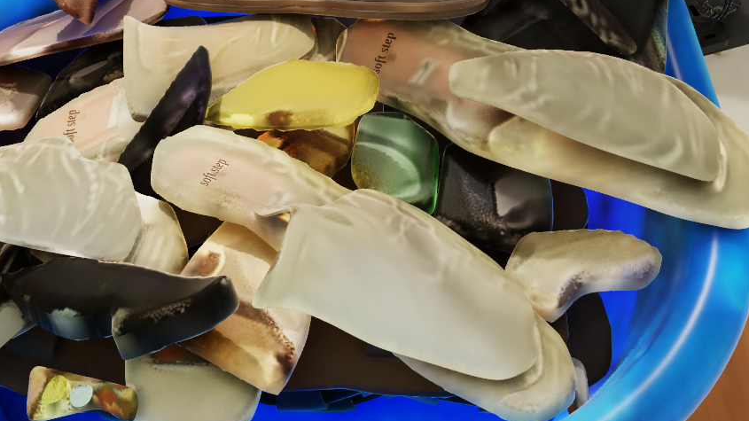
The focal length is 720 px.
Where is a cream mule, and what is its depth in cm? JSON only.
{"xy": [612, 146], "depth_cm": 36.0}
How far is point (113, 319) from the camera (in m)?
0.372
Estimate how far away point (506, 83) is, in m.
0.374
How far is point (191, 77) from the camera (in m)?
0.452
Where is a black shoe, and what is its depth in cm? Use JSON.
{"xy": [47, 295], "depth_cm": 39.9}
